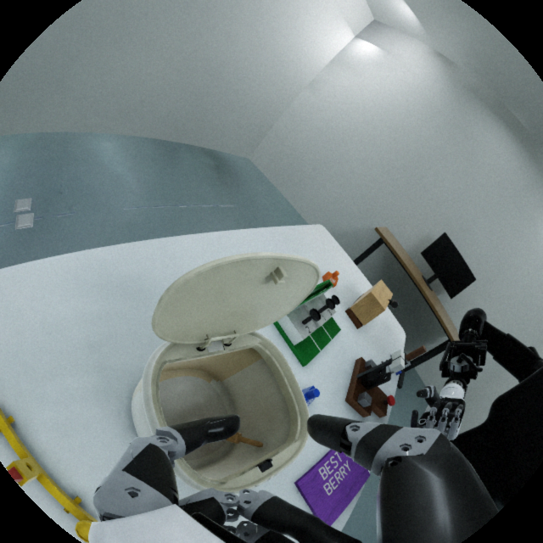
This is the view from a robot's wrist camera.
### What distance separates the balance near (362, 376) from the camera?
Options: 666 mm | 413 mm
413 mm

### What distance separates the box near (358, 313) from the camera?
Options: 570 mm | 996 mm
570 mm

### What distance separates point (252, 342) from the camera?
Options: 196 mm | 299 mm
196 mm

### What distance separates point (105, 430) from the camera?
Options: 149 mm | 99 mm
149 mm

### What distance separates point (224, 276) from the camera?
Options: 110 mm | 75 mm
110 mm

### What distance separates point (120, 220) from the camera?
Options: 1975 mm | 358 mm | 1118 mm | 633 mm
1118 mm

